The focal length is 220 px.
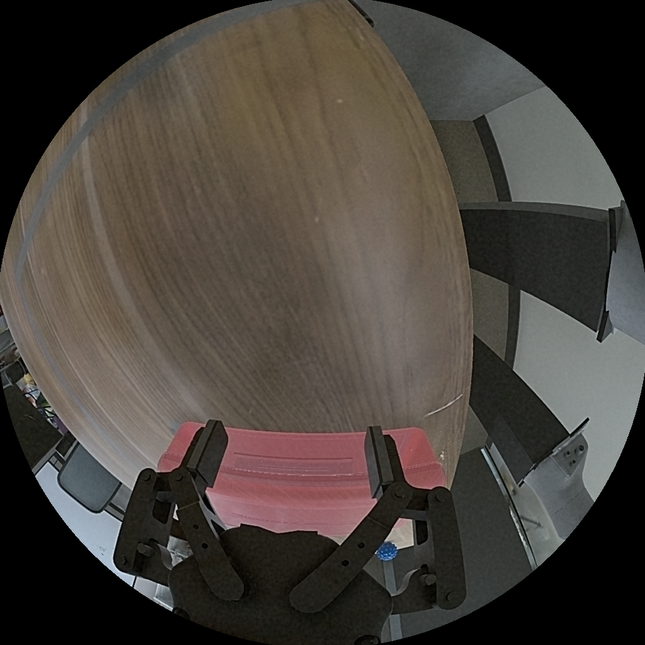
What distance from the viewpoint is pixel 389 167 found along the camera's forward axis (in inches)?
3.38

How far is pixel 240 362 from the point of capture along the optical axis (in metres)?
0.130

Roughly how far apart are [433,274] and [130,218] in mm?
178

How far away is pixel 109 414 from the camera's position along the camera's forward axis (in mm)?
167

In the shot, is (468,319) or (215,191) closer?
(215,191)

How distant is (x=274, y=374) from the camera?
0.133m

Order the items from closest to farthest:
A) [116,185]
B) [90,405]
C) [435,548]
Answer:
[435,548] < [116,185] < [90,405]

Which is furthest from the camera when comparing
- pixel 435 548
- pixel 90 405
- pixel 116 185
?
pixel 90 405

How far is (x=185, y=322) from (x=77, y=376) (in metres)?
0.222

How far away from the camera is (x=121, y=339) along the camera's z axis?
12.3 centimetres

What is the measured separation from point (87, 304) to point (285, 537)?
0.209 meters

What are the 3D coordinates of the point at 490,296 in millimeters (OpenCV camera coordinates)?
(950, -144, 1015)

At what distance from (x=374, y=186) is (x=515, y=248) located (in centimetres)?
35.2

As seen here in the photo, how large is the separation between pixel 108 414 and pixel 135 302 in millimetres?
194

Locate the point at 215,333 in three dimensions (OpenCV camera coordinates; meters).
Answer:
(-0.062, 0.006, 0.121)

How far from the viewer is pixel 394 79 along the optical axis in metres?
0.062

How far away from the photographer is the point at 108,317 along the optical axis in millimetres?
116

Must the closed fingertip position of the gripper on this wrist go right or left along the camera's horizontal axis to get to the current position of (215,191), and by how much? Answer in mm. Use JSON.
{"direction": "left", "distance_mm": 36}

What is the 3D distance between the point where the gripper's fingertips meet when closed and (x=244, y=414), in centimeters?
4.7

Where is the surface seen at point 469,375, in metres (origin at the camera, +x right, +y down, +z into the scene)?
(0.108, 0.039, 0.137)

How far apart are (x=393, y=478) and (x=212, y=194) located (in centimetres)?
15.9

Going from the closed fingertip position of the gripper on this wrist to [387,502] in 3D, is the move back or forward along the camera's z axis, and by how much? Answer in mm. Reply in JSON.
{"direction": "back", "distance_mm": 54}

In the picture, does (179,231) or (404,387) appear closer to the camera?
(179,231)

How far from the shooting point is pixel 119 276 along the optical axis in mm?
104

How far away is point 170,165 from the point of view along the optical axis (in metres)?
0.080

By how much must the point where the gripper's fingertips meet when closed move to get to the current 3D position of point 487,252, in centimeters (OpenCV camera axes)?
(34.9, -20.4, 22.9)
